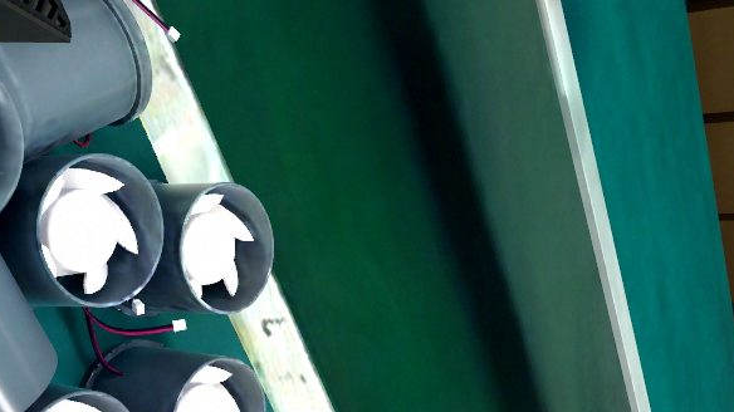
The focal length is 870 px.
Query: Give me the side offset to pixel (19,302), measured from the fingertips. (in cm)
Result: Looks like 4 cm to the left.
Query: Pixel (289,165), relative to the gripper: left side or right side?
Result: Looks like right.
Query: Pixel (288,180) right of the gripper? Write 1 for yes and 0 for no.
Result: 1
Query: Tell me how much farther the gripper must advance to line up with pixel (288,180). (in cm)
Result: Roughly 28 cm.
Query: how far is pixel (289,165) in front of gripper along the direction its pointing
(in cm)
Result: Around 28 cm forward.
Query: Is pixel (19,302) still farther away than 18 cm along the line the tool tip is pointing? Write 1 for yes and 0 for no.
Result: 0
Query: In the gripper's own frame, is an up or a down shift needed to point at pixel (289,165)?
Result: Shift up.
